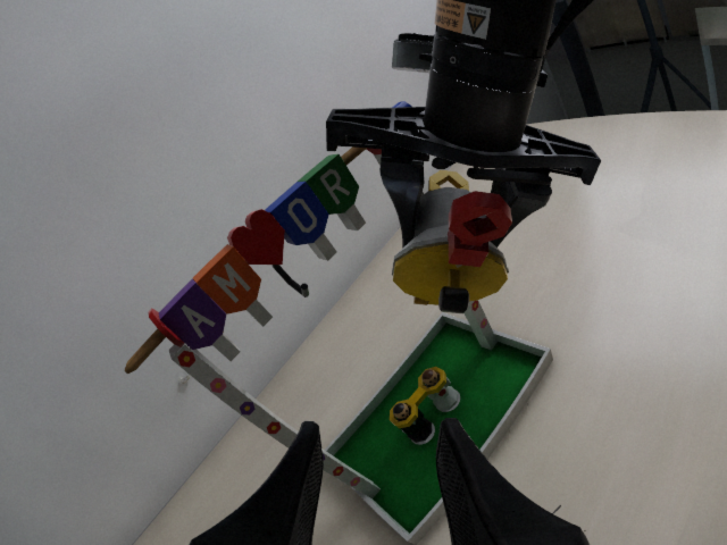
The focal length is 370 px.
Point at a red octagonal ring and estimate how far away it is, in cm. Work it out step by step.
Position in the image: (465, 228)
Edges: (449, 230), (508, 205)
Span in the image = √((508 - 449)² + (230 - 205)²) = 64 px
Actual span ≈ 3.0 cm
Distance = focal length · actual span / span in the image = 370 · 3.0 / 64 = 17.3 cm
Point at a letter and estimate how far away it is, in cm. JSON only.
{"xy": [181, 312], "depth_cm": 21.1}
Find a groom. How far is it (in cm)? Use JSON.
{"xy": [422, 432], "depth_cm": 37.0}
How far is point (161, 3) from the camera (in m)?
0.404
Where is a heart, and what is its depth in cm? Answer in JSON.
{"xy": [259, 229], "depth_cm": 23.3}
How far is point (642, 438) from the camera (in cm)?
24.1
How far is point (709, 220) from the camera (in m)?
0.335
